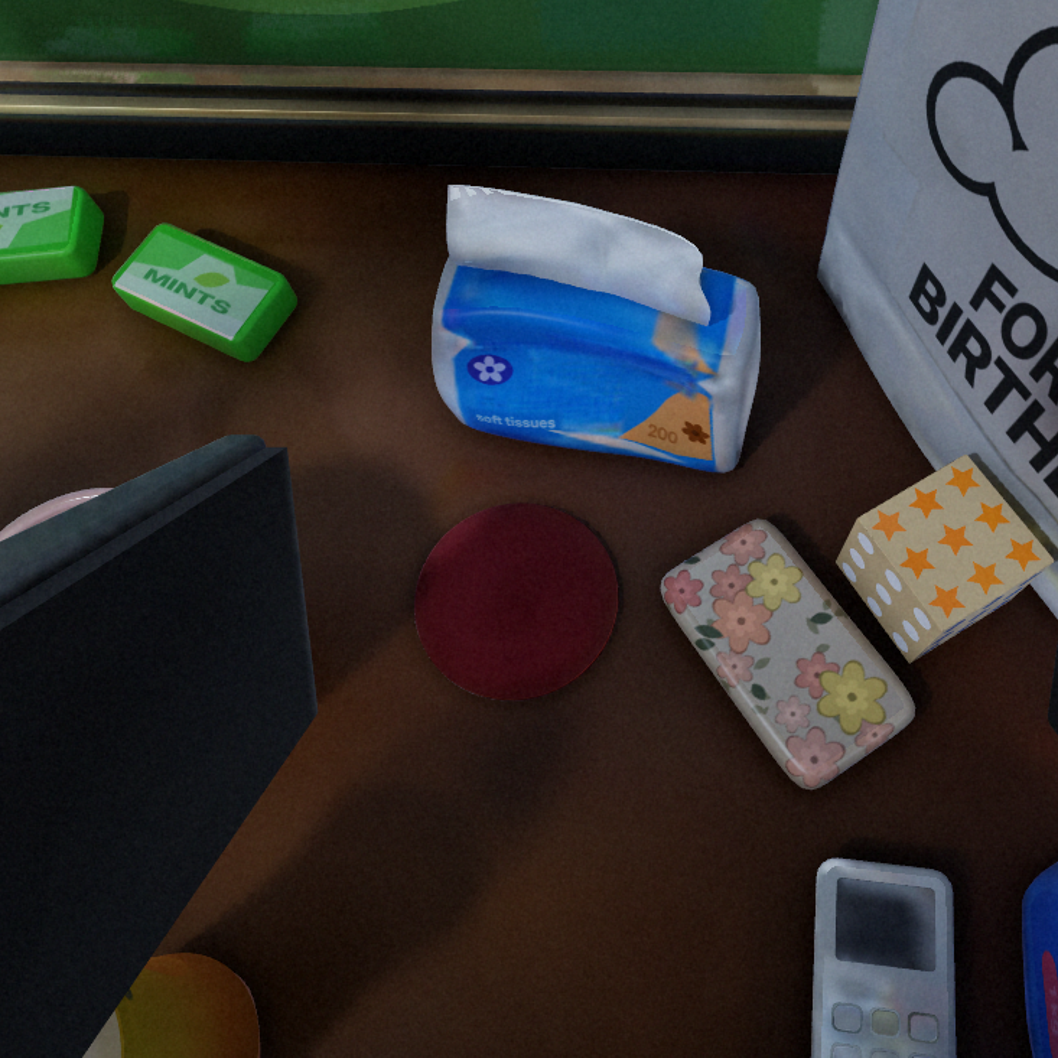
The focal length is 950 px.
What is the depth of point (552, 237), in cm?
37.5
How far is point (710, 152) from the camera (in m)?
0.503
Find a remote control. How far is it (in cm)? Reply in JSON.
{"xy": [882, 941], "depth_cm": 35.3}
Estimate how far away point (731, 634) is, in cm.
40.1
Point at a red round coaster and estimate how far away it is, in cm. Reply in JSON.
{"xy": [549, 609], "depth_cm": 42.5}
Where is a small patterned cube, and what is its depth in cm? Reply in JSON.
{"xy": [941, 586], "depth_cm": 36.9}
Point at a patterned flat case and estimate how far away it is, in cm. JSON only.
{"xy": [781, 663], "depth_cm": 39.5}
